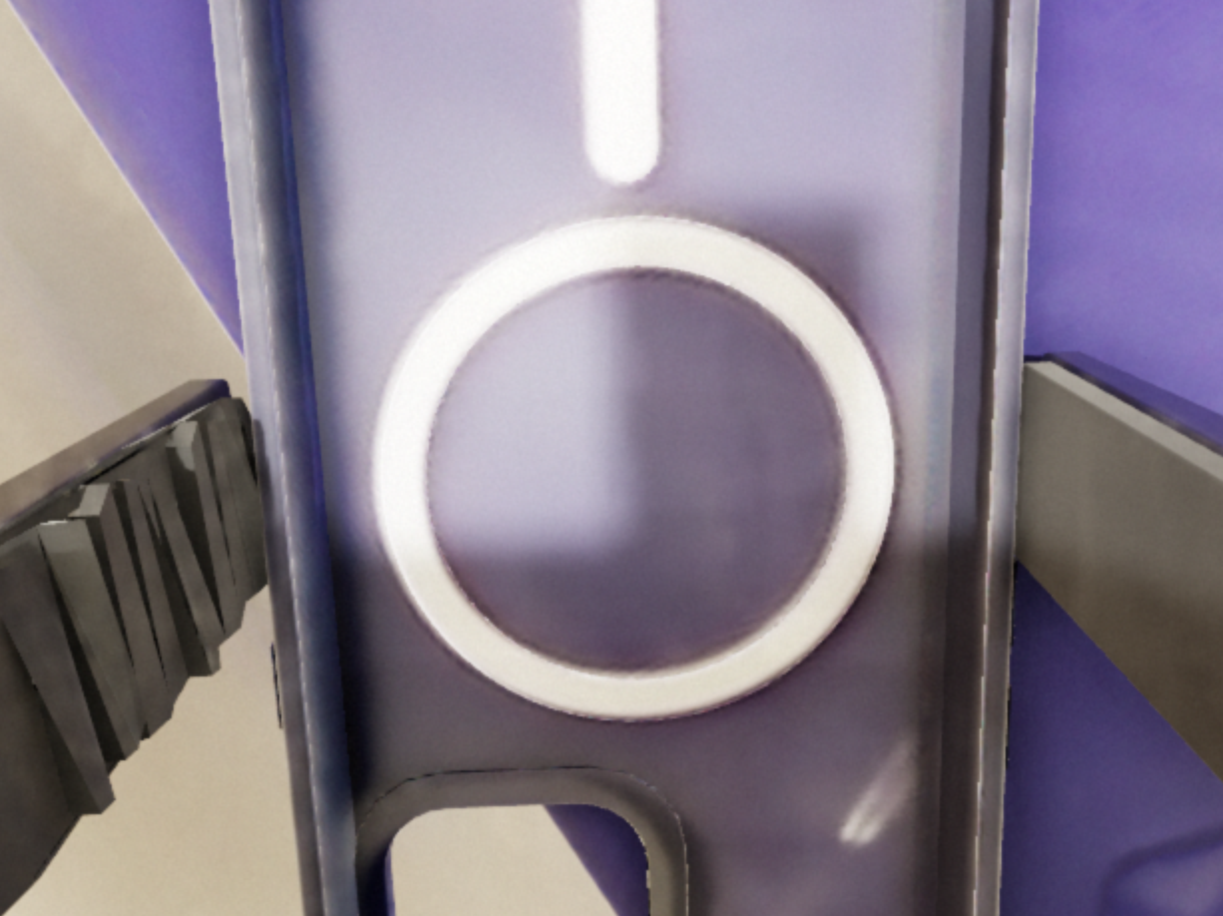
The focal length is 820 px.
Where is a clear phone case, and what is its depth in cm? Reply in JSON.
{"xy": [703, 567], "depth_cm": 9.2}
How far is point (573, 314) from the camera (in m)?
0.088
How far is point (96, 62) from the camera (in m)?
0.086
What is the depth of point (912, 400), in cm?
8.9
